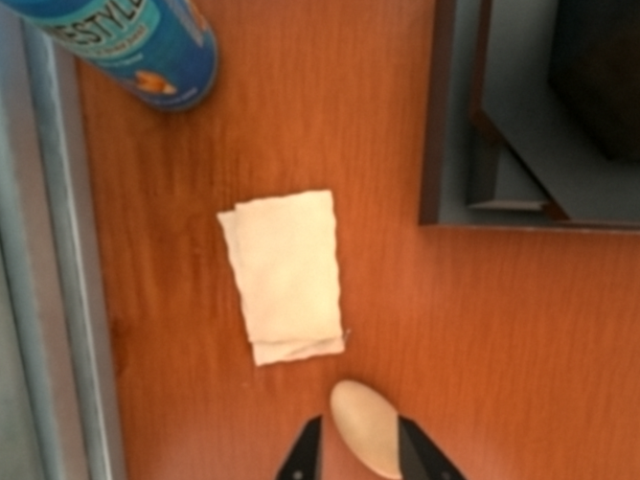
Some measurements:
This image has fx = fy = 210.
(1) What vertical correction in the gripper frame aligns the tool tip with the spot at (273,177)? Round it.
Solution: up: 0.15 m
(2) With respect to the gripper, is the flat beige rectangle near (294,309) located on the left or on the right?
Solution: left
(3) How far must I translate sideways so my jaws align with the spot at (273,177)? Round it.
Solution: left: 0.06 m
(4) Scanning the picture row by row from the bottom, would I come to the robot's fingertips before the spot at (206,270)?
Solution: yes
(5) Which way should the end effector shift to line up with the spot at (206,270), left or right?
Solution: left
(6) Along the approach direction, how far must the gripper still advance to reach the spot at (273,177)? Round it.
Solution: 0.03 m
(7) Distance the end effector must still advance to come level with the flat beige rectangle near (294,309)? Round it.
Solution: 0.04 m
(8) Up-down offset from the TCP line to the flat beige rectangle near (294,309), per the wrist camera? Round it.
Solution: up: 0.06 m
